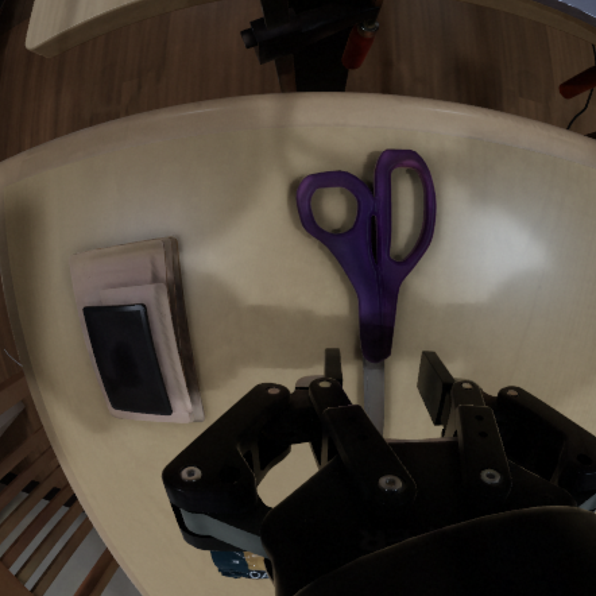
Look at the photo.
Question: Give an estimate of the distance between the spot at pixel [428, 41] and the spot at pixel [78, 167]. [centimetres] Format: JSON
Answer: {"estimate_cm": 103}

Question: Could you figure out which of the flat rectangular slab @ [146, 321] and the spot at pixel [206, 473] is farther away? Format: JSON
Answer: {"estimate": "flat rectangular slab @ [146, 321]"}

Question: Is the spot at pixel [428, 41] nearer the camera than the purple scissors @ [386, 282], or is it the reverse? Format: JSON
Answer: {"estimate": "purple scissors @ [386, 282]"}

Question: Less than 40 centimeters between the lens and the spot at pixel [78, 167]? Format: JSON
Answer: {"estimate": true}

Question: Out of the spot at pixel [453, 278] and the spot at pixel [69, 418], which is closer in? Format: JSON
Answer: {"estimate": "spot at pixel [453, 278]"}

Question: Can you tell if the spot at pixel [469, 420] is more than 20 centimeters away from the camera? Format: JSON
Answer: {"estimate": false}

